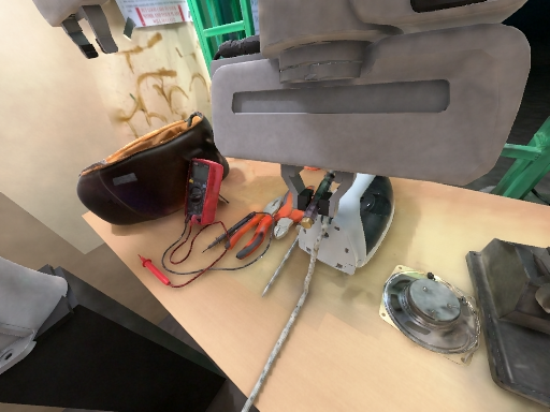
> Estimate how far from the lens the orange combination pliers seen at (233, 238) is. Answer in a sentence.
It's 36.1 cm away.
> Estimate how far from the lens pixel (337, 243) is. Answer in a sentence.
It's 24.6 cm away.
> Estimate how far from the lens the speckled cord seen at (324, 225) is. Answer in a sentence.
It's 22.1 cm away.
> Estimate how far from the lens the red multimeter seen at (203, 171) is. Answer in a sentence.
It's 38.6 cm away.
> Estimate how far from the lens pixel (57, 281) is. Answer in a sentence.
It's 34.7 cm away.
